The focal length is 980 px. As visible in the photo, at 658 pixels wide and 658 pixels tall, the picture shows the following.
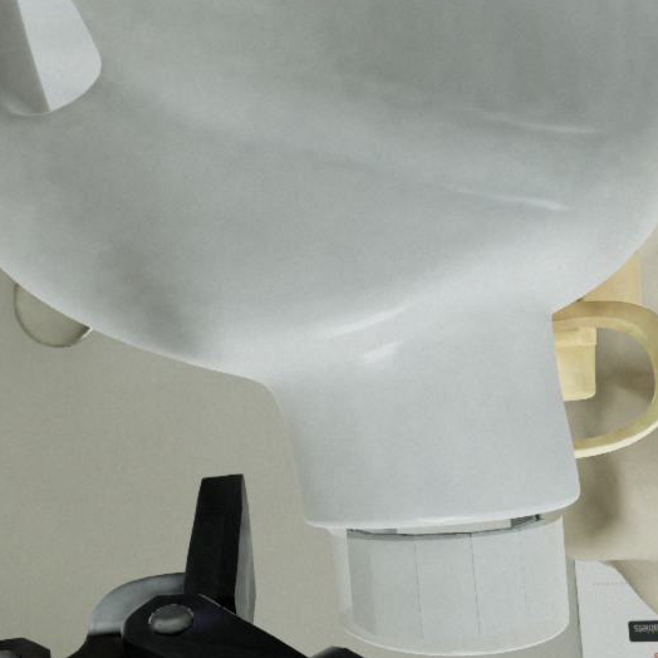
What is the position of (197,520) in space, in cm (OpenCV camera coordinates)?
(-1.9, 2.7, 13.9)

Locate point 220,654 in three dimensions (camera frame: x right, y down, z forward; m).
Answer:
(-0.012, 0.035, 0.104)

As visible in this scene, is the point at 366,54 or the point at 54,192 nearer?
the point at 366,54

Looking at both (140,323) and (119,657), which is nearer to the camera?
(119,657)

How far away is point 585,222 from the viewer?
17.6 centimetres

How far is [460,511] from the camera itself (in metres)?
0.174

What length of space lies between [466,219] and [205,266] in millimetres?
47

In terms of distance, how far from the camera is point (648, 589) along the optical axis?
427 mm

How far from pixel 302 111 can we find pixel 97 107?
0.141 feet

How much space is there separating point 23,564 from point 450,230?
97.2cm

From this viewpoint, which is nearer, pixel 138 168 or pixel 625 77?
pixel 625 77

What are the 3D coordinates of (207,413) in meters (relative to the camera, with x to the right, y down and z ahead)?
(-0.125, 0.087, 1.009)

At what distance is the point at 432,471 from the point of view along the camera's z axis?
17.5cm

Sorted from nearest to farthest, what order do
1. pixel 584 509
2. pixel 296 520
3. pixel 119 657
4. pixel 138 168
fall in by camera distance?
1. pixel 119 657
2. pixel 138 168
3. pixel 584 509
4. pixel 296 520

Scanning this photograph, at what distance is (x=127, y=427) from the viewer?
1025 mm

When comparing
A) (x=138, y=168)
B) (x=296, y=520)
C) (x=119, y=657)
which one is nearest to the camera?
(x=119, y=657)

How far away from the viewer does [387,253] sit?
171 mm

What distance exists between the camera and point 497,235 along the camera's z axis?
0.172 metres

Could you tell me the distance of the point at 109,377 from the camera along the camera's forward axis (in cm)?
103.3

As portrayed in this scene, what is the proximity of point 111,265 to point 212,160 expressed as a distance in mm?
27

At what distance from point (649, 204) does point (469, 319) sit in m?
0.046

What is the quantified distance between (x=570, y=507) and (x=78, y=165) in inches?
10.55

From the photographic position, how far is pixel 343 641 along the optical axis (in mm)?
965
